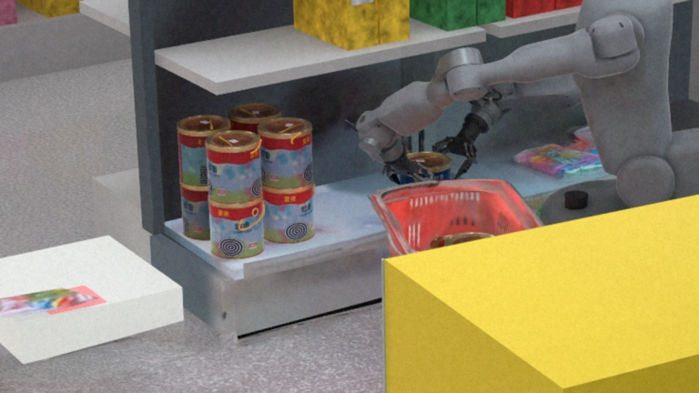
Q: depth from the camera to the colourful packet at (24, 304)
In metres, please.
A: Around 4.53 m.
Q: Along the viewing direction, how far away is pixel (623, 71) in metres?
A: Around 4.31 m.
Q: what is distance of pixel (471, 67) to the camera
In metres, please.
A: Around 4.37 m.
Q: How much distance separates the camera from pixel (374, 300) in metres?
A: Around 4.83 m.
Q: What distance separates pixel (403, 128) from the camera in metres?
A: Around 4.59 m.
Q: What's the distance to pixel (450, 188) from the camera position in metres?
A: Around 4.76 m.
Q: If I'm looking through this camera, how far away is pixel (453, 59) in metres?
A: Around 4.39 m.
